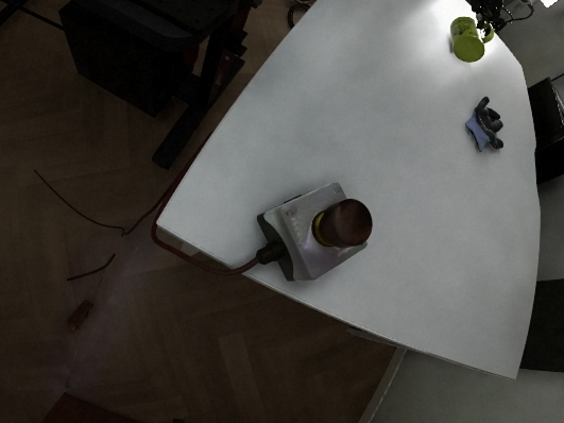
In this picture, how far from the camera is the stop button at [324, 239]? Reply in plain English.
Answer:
The depth is 0.257 m.
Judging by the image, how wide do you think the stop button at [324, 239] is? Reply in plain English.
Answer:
roughly 0.075 m
